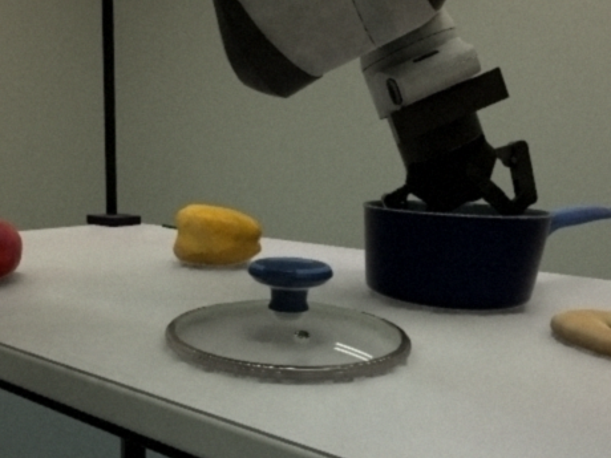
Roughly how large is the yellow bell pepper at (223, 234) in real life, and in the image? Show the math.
Physical size ≈ 9.5 cm
Edges: (177, 234), (261, 234)
Size in the image = 261 - 177 = 84 px
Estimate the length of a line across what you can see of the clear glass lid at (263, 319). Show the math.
Physical size ≈ 16.0 cm
Edges: (174, 319), (384, 319)
Size in the image = 384 - 174 = 210 px
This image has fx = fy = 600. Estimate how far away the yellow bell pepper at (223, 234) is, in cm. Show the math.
Distance = focal length * physical size / size in the image = 600 * 9.5 / 84 = 67.9 cm
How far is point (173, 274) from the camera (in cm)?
64.5
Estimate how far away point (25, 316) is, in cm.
45.9
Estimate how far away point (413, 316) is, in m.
0.502
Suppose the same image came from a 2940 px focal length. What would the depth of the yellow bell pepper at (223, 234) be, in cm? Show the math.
Distance = focal length * physical size / size in the image = 2940 * 9.5 / 84 = 332.5 cm
